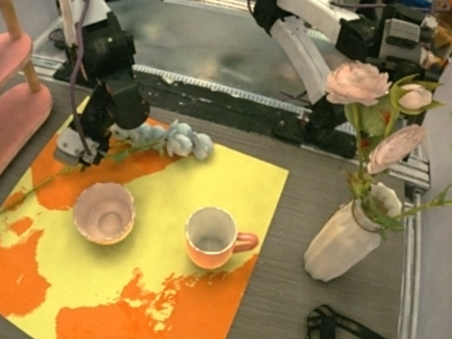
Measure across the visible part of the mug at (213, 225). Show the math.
Physical span ≈ 9.2 cm
Opposite edges: (204, 207), (229, 257)
Span in the image = √((229 - 204)² + (257 - 207)²) = 56 px
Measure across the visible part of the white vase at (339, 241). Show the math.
Physical span ≈ 8.3 cm
Opposite edges: (324, 224), (357, 262)
Span in the image = √((357 - 324)² + (262 - 224)²) = 50 px
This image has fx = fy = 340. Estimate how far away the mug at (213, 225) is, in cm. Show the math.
Distance from the camera = focal length × physical span / span in the image = 340 × 9.2 / 56 = 55.9 cm
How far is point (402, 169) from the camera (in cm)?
77.5
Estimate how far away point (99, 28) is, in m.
0.432
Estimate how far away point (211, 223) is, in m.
0.580
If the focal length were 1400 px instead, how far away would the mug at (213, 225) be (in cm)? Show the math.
Distance from the camera = focal length × physical span / span in the image = 1400 × 9.2 / 56 = 230.0 cm
